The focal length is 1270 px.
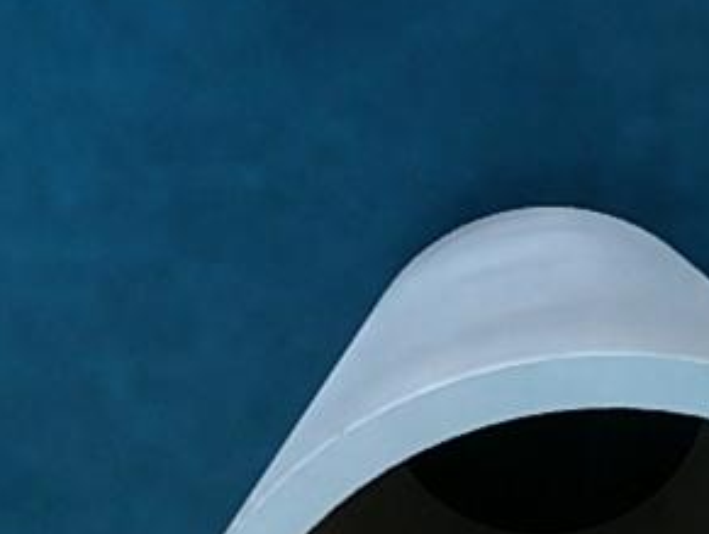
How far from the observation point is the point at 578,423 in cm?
16.1

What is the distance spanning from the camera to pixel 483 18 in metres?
0.156

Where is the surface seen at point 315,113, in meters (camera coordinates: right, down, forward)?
(-0.005, -0.019, 0.160)

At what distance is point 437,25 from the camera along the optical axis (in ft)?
0.514

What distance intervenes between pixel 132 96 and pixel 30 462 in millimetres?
49

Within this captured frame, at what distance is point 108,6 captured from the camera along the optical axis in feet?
0.530

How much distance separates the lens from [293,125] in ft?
0.526

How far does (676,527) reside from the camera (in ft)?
0.475

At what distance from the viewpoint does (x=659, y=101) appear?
154 millimetres

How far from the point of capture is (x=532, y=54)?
156 mm

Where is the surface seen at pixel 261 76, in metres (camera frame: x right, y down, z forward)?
(-0.011, -0.024, 0.160)

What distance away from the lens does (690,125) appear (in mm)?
154

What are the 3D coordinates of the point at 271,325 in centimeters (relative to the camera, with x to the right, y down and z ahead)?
(-1.0, 0.7, 16.4)
